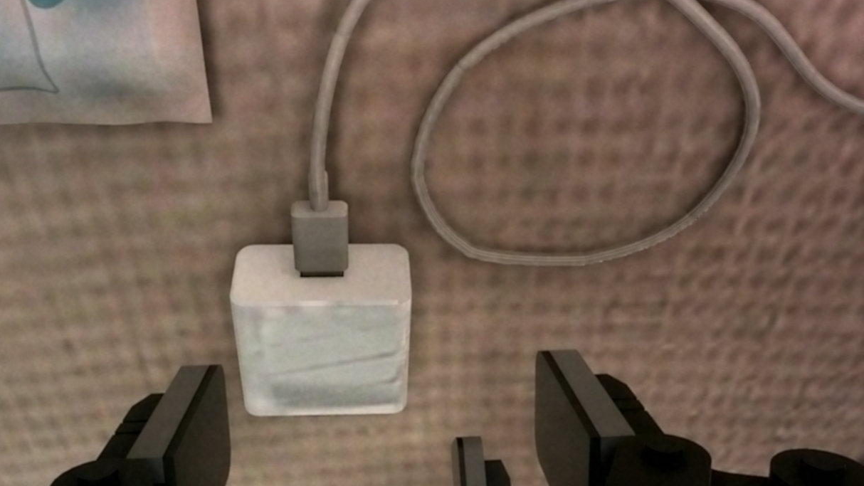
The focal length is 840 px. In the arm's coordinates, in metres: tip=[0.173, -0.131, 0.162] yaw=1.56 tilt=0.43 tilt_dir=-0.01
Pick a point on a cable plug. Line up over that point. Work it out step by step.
Cable plug: at (311, 255)
Going straight down, the gripper lands at: (372, 124)
Error right in the picture ≈ -0.019 m
Error up in the picture ≈ -0.032 m
Picture right, in the arm's axes = (cos(yaw), sin(yaw)) = (cos(1.56), sin(1.56)) = (0.011, 1.000)
Picture up, in the arm's axes = (-sin(yaw), cos(yaw)) = (-1.000, 0.011)
Move = error right × picture right + error up × picture up = -0.019 × (0.011, 1.000) + (-0.032) × (-1.000, 0.011) = (0.032, -0.019) m
Target = tip + move = (0.173, -0.131) + (0.032, -0.019) = (0.205, -0.150) m
Length of the move = √(0.032² + (-0.019)²) = 0.037 m
Already lined up (within 0.02 m)? 0.037 ≥ 0.02, so no
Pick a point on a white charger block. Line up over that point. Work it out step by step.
White charger block: at (324, 350)
Going straight down, the gripper lands at: (372, 124)
Error right in the picture ≈ -0.016 m
Error up in the picture ≈ -0.060 m
Picture right, in the arm's axes = (cos(yaw), sin(yaw)) = (cos(1.56), sin(1.56)) = (0.011, 1.000)
Picture up, in the arm's axes = (-sin(yaw), cos(yaw)) = (-1.000, 0.011)
Move = error right × picture right + error up × picture up = -0.016 × (0.011, 1.000) + (-0.060) × (-1.000, 0.011) = (0.060, -0.017) m
Target = tip + move = (0.173, -0.131) + (0.060, -0.017) = (0.233, -0.148) m
Length of the move = √(0.060² + (-0.017)²) = 0.062 m
Already lined up (within 0.02 m)? 0.062 ≥ 0.02, so no
